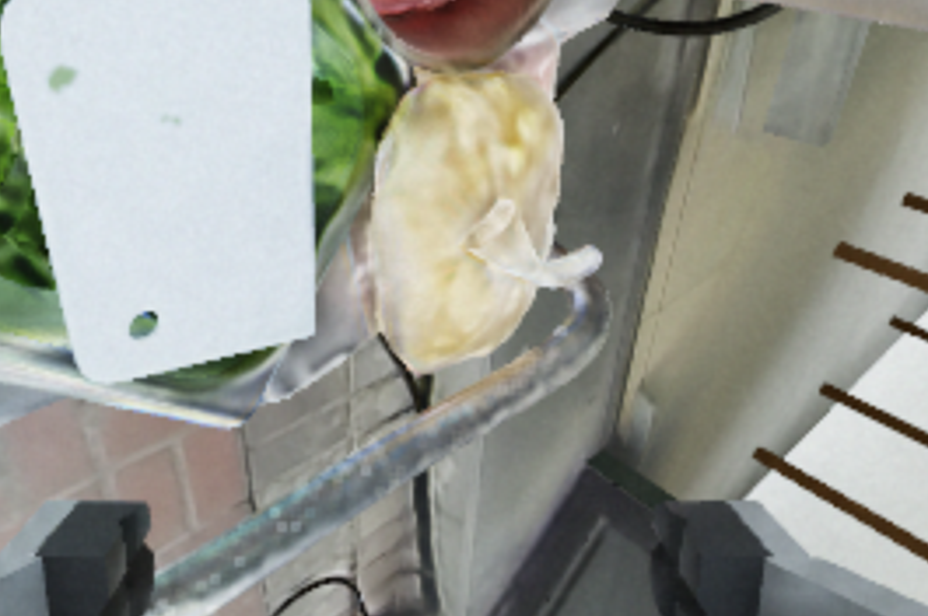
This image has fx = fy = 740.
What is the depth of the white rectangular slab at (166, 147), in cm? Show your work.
Real size ≈ 8.7 cm
Edge pixels: (31, 179), (311, 113)
Apparent size = sqrt((311 - 31)^2 + (179 - 113)^2) = 288 px
Depth = focal length * real size / apparent size = 740 * 8.7 / 288 = 22.4 cm
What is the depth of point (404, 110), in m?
0.26
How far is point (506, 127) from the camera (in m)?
0.28
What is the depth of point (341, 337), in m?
0.31
